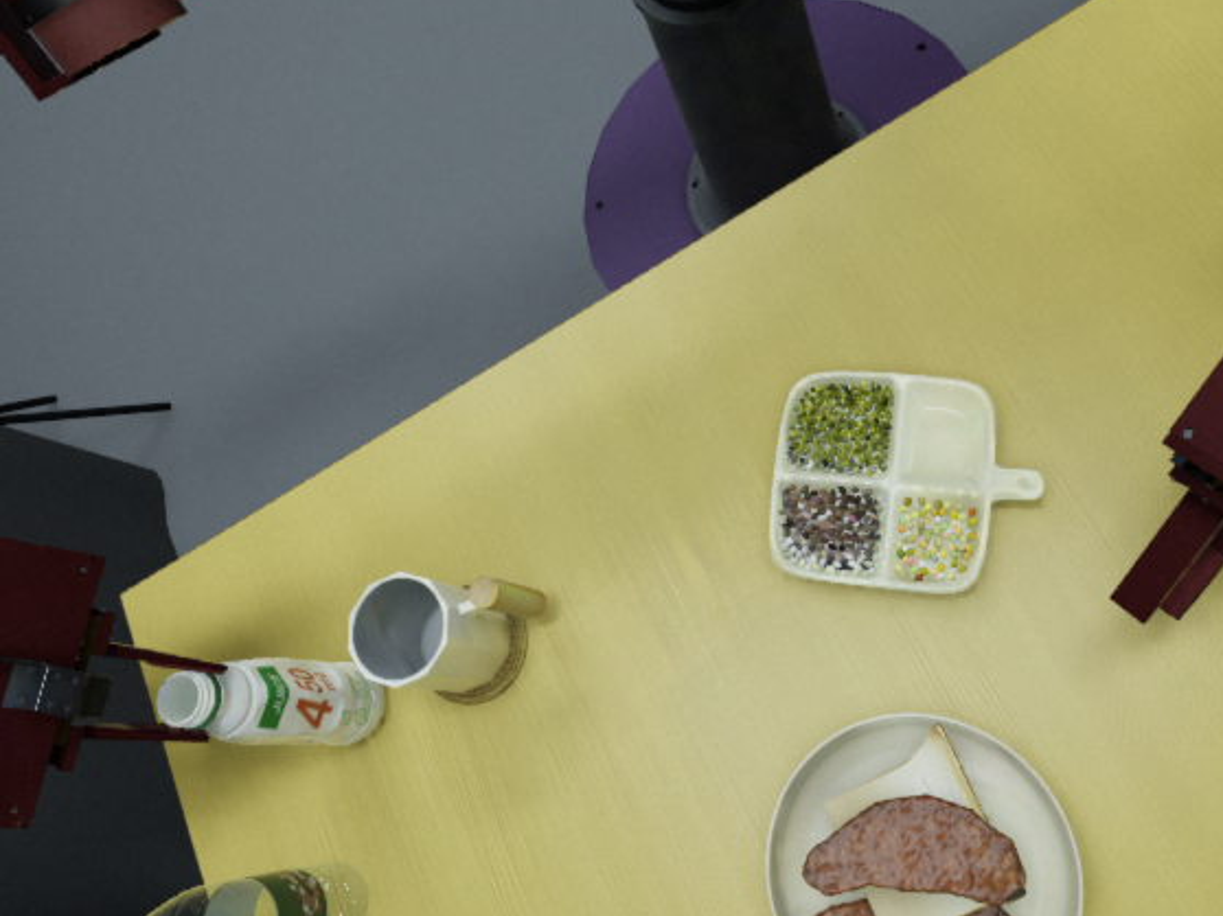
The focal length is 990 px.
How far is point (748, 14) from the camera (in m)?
0.914
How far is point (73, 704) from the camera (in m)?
0.562
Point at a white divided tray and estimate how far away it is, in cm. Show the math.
Position in the image: (956, 410)
Edge pixels: (773, 467), (1040, 497)
Size in pixels = √((1040 − 773)² + (497 − 467)²) = 269 px
True size ≈ 19.7 cm
Distance = focal length × true size / size in pixels = 990 × 19.7 / 269 = 72.5 cm
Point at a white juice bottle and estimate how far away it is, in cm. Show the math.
Position in the image: (294, 689)
Edge pixels: (270, 659), (270, 745)
Size in pixels = 745 − 659 = 86 px
True size ≈ 6.2 cm
Distance = focal length × true size / size in pixels = 990 × 6.2 / 86 = 71.4 cm
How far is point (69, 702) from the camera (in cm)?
56.4
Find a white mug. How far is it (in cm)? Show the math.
Position in the image: (448, 636)
Edge pixels: (349, 628), (508, 636)
Size in pixels = √((508 − 349)² + (636 − 628)²) = 159 px
True size ≈ 12.3 cm
Distance = focal length × true size / size in pixels = 990 × 12.3 / 159 = 76.6 cm
